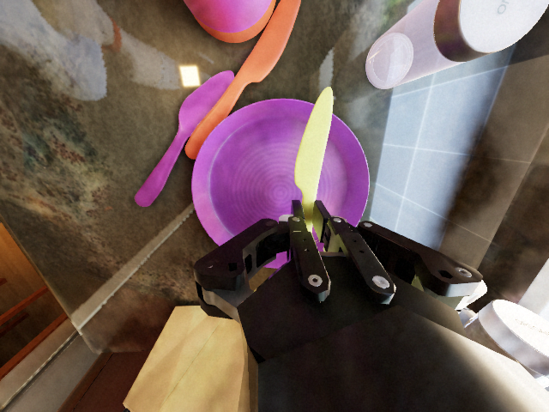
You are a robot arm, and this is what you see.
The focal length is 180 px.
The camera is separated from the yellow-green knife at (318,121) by 5 inches.
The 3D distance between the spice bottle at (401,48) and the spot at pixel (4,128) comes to 14 inches.
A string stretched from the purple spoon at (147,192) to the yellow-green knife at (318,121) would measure 8 inches.
